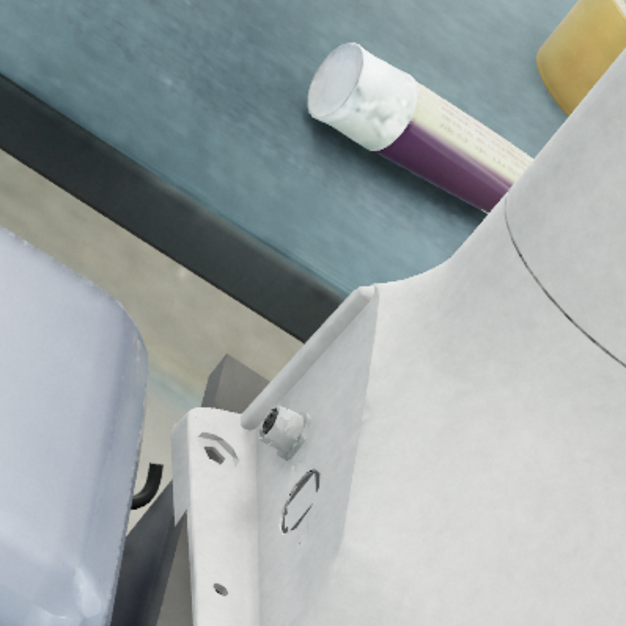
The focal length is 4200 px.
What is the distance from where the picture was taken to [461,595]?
52.04 inches

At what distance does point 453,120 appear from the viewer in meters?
1.704

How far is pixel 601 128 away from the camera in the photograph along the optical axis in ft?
4.407

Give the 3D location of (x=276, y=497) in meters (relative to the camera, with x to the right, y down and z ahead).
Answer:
(-0.012, 0.061, 1.394)

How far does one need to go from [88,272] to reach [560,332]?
1800mm

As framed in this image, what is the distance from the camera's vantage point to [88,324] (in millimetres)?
1399

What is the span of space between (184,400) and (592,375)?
173.6 centimetres

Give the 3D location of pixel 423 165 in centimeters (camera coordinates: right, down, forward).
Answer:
(4.5, -6.0, 170.2)

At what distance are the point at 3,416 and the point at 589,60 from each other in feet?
1.944

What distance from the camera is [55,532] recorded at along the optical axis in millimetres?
1290

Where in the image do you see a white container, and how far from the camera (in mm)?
(469, 176), 1708 mm

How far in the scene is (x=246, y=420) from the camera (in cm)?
144.4

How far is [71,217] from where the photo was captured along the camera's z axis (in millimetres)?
3177

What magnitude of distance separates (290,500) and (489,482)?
7.9 centimetres

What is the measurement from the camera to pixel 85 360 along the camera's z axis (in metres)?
1.380
